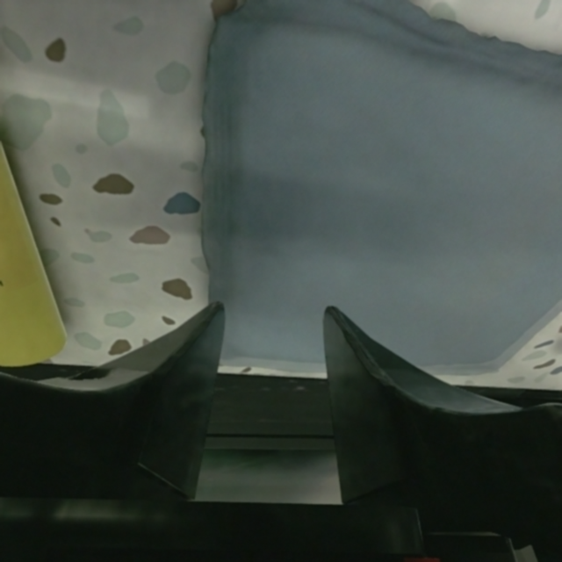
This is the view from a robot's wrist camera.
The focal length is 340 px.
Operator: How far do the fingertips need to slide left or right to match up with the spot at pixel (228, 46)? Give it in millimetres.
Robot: It's 20 millimetres to the left.
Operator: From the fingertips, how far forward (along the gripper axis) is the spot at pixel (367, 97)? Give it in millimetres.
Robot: Something like 67 millimetres.
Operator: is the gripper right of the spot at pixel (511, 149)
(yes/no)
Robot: No
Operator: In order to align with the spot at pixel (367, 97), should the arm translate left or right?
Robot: Right.
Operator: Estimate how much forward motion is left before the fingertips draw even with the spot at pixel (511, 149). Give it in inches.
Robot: 2.8 inches from the fingertips.
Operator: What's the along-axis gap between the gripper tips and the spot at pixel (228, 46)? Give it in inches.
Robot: Estimated 2.6 inches.
